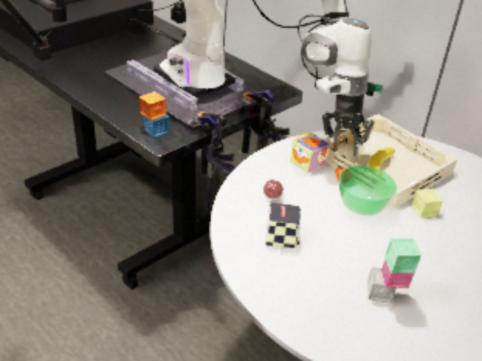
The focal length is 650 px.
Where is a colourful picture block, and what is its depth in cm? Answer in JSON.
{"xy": [301, 155], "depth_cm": 180.6}
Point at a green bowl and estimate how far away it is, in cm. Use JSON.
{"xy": [378, 192], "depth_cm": 174.7}
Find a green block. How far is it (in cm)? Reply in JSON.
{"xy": [405, 262], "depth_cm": 136.7}
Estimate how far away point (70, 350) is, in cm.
214.6
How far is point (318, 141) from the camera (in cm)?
181.8
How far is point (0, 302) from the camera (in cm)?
227.3
